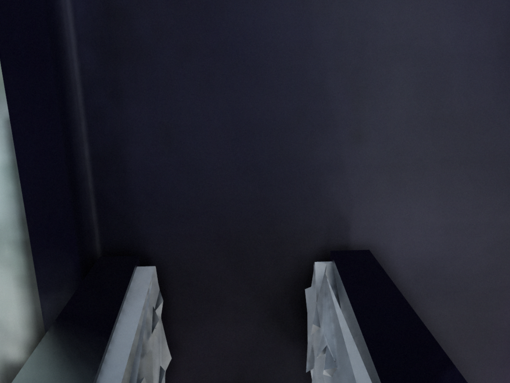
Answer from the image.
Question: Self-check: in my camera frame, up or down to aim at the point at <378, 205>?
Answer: up

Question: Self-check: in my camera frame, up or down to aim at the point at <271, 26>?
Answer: up

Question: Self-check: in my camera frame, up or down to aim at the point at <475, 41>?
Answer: up

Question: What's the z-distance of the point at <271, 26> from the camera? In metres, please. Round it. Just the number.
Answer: 0.06

